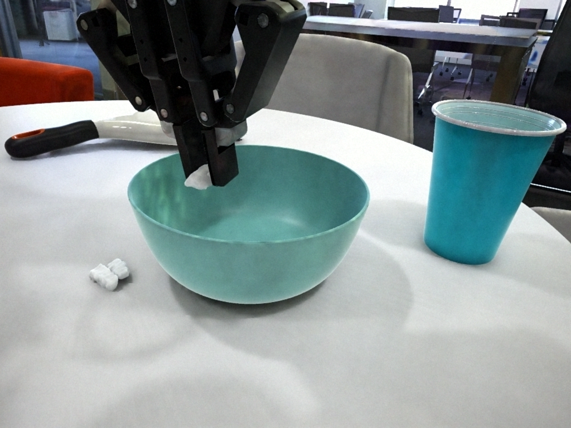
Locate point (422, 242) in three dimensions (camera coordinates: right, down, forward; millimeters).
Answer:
(123, 25, 374)

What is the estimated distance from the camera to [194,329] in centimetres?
26.2

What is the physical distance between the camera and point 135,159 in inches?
20.47

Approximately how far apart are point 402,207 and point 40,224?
34.7 centimetres

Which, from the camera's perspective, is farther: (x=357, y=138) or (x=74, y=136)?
(x=357, y=138)

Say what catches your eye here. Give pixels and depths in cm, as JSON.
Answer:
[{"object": "teal bowl", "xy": [259, 234], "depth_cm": 36.2}, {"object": "turquoise cup", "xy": [478, 202], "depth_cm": 31.2}]

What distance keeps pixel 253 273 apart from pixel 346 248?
6.7cm

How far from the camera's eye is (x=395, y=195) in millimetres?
462

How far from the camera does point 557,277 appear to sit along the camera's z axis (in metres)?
0.334

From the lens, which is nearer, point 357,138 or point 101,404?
point 101,404

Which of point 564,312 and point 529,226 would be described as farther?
point 529,226

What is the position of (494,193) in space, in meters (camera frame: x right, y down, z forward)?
(0.154, -0.015, 0.306)

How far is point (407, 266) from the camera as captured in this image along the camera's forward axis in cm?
33.8

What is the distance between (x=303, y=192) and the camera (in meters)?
0.372

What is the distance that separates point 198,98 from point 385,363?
0.601ft

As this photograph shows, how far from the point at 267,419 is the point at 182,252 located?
0.331 ft

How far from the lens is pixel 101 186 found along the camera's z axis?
1.457 ft

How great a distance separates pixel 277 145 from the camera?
1.970 feet
